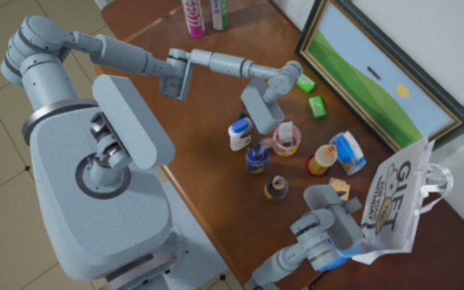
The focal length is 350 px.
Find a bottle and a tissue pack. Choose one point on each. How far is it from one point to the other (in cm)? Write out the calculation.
Bottle: at (326, 160), depth ~ 112.9 cm
Tissue pack: at (346, 146), depth ~ 122.7 cm
Gap in the image plane ~ 10.7 cm
Depth gap = 122.7 - 112.9 = 9.8 cm
Total distance = sqrt(gap in the image plane**2 + depth gap**2) = sqrt(10.7**2 + 9.8**2) = 14.5 cm
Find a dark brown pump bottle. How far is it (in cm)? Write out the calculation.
Location: (276, 192)
Edge pixels: (264, 188), (287, 188)
Size in pixels = 287 - 264 = 23 px
Actual size ~ 7.7 cm
Distance from the camera = focal length * actual size / size in pixels = 350 * 7.7 / 23 = 117.2 cm
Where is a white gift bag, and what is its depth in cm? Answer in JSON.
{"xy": [391, 216], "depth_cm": 99.8}
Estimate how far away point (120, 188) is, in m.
0.61
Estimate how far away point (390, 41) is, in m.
1.05
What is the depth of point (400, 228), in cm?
91.5
